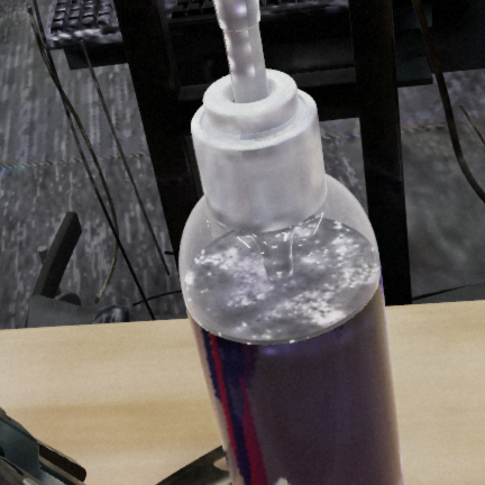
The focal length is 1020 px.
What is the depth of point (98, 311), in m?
1.588
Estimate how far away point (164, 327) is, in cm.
43.8
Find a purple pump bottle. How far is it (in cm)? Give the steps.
Position in the image: (292, 342)
Edges: (196, 347), (387, 327)
Span in the image = √((387 - 196)² + (347 - 327)²) = 192 px
True span ≈ 4.5 cm
Distance = focal length × true span / span in the image = 1020 × 4.5 / 192 = 23.9 cm
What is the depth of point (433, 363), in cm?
40.0
